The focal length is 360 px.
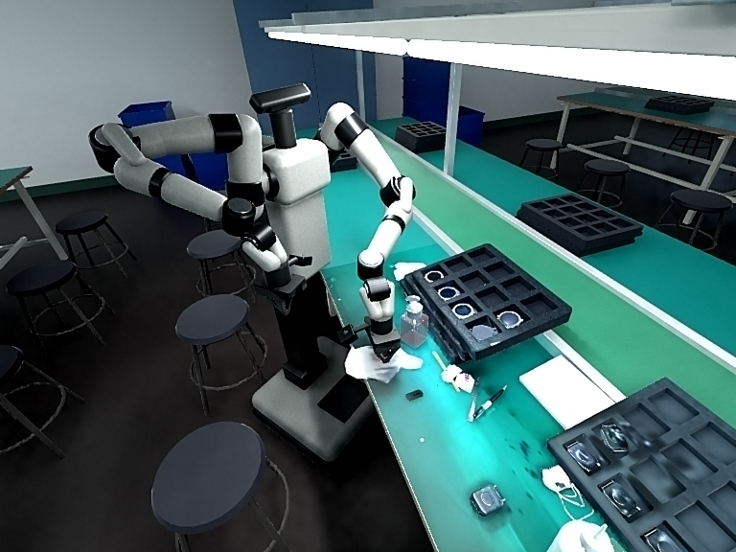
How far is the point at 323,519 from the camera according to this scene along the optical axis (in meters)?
1.333

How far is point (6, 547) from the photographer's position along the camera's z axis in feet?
4.302

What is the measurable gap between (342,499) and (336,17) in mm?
1877

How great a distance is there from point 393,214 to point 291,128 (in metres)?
0.348

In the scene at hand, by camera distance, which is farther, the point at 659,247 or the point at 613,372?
the point at 659,247

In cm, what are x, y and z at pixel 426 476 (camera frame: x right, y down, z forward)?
(11.7, 39.7, 71.6)

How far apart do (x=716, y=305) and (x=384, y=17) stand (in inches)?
61.07

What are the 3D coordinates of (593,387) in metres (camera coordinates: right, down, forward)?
(0.513, 0.254, 0.822)

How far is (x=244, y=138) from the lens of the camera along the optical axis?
2.776ft

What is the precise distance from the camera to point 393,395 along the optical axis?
87.5cm

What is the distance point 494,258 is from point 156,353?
76.41 inches

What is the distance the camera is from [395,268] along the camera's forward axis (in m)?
1.317

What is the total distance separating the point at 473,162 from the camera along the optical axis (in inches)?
87.29

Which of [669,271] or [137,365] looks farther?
[137,365]

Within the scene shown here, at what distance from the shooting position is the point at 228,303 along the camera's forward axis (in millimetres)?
1675

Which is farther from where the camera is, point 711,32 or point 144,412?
point 144,412

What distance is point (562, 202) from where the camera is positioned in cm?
153.5
